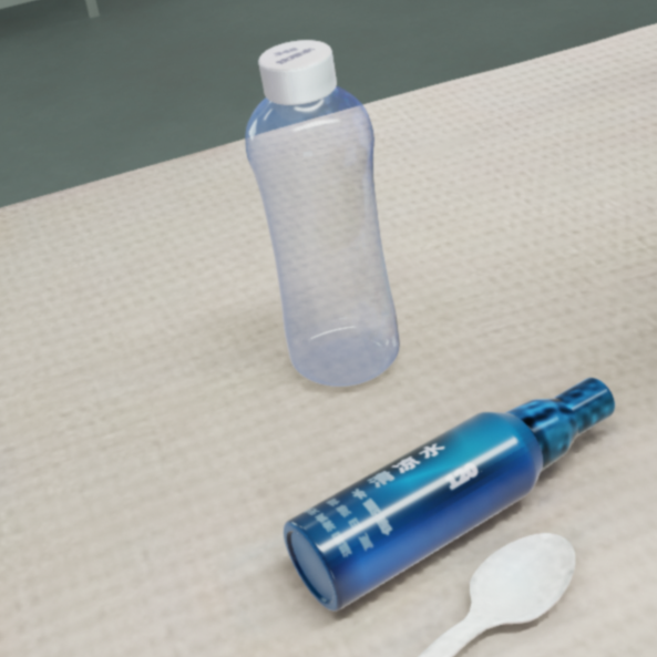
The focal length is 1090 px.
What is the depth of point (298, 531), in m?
0.412
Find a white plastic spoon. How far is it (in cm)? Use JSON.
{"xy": [515, 593], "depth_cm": 42.0}
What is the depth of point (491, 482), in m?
0.430
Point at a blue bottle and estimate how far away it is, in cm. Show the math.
Location: (344, 553)
Edge pixels: (298, 574), (536, 438)
Apparent size = √((536 − 298)² + (574 − 438)²) = 274 px
Real size ≈ 11.0 cm
Depth = focal length × real size ÷ apparent size = 1090 × 11.0 ÷ 274 = 43.8 cm
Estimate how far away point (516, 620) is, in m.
0.402
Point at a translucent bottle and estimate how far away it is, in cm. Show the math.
Location: (330, 221)
Edge pixels: (272, 247), (379, 230)
Apparent size = √((379 − 272)² + (247 − 230)²) = 108 px
Real size ≈ 5.0 cm
Depth = focal length × real size ÷ apparent size = 1090 × 5.0 ÷ 108 = 50.5 cm
